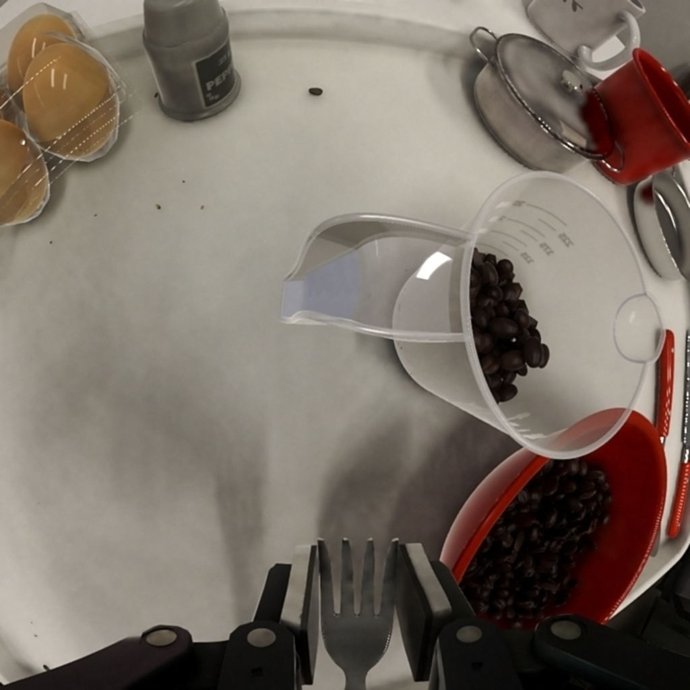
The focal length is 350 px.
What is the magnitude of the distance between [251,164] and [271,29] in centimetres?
9.7

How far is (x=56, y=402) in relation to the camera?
0.420 feet

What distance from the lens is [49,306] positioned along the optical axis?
128 mm

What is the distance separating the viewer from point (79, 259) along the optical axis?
0.432 feet

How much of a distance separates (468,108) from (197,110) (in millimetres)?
156

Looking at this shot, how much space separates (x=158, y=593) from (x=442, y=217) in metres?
0.248

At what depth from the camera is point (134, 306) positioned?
137mm

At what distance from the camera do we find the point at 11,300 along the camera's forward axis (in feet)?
0.402

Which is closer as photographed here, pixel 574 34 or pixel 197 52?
pixel 197 52

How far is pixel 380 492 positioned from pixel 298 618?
0.348ft

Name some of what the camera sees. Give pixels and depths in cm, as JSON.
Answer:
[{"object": "small steel pot", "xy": [536, 153], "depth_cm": 16.0}, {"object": "grey shaker", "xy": [191, 91], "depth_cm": 12.1}, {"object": "clear measuring cup", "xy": [569, 345], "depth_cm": 12.7}]

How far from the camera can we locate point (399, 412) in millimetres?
159

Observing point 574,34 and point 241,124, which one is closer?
point 241,124

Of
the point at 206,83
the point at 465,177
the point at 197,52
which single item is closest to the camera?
the point at 197,52

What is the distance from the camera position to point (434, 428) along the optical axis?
16.2 centimetres

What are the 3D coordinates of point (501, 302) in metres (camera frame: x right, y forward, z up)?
(0.071, 0.148, 0.019)

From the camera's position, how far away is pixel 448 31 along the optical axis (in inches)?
5.80

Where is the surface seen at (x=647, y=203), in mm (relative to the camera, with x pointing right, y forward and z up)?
(233, 181, 109)
